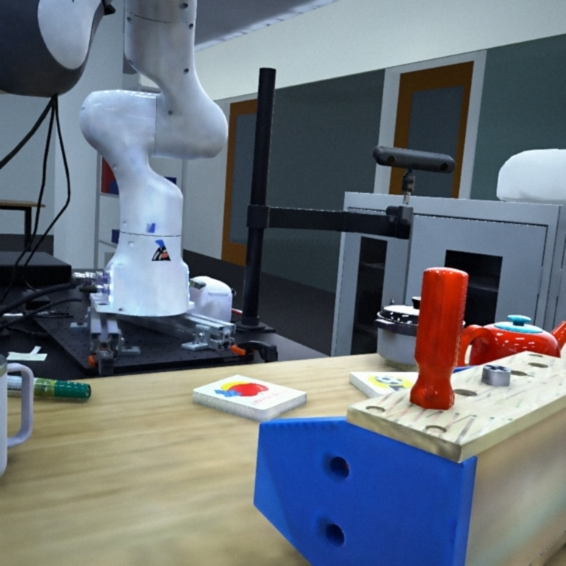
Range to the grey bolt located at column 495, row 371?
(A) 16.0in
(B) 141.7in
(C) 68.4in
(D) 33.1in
A
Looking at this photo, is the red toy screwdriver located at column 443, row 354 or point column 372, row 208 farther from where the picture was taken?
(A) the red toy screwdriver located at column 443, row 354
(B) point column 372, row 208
B
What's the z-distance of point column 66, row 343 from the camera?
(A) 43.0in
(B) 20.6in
A
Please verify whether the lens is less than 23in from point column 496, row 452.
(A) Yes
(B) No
A
